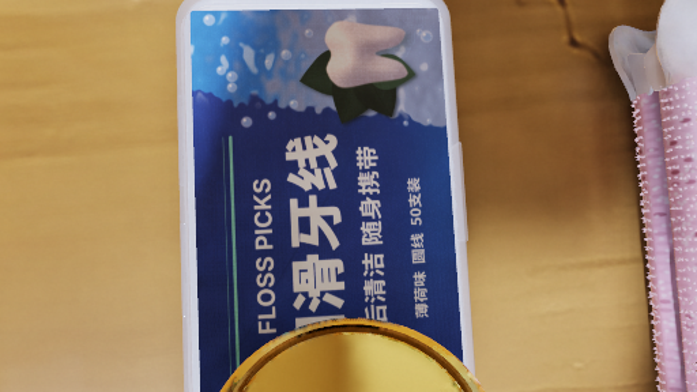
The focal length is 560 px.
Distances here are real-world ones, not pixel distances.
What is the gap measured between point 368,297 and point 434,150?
3.4 cm

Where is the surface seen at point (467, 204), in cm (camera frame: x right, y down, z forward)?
(3.3, 0.2, 15.5)

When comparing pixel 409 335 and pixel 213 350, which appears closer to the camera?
pixel 409 335

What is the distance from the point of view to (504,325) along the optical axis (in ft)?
0.50

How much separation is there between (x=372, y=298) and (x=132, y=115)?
0.08 meters

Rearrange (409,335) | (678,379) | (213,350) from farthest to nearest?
1. (678,379)
2. (213,350)
3. (409,335)

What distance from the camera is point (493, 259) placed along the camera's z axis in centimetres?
15.4

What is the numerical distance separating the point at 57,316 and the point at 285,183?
0.247ft

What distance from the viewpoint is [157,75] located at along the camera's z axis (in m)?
0.15

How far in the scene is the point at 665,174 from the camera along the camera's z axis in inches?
5.72

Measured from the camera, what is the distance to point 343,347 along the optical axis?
0.205 ft

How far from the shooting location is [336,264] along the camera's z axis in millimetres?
115

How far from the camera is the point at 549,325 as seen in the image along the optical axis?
154 mm

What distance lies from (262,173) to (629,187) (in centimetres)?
10.7

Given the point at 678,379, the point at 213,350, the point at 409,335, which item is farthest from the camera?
the point at 678,379

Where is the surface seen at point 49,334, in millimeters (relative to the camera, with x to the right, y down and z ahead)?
(-76, 35, 143)

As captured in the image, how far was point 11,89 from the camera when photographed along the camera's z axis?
0.486 ft

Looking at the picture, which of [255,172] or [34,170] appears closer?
[255,172]

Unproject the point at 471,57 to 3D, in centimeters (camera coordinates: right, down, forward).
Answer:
(3.5, -3.9, 15.9)

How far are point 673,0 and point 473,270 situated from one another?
82 millimetres

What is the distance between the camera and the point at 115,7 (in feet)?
0.50
